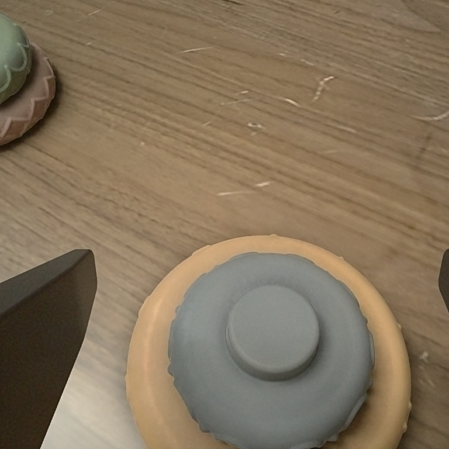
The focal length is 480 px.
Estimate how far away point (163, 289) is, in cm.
16.7
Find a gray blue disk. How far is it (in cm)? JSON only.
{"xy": [292, 378], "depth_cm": 13.1}
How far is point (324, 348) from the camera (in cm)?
13.6
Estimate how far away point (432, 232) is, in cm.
19.7
